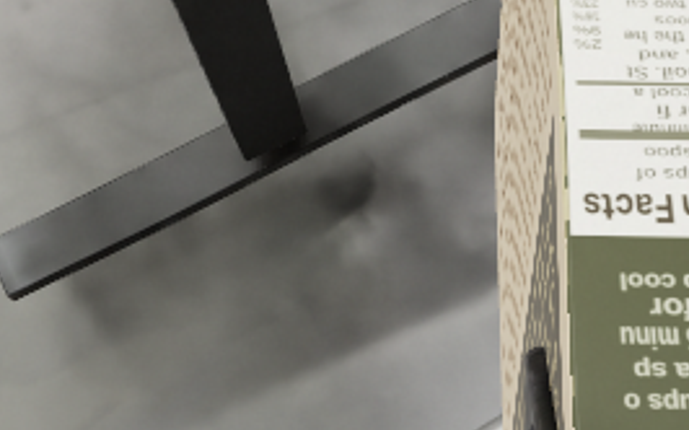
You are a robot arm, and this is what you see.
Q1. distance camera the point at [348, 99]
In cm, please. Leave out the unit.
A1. 129.1

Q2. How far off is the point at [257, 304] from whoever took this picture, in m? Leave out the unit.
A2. 1.361

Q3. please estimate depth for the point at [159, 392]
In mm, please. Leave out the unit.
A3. 1340

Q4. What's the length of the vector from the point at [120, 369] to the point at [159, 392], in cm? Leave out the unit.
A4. 4.7

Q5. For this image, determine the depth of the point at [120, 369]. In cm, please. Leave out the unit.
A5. 135.0

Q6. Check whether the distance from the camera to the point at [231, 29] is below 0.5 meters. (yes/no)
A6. No.

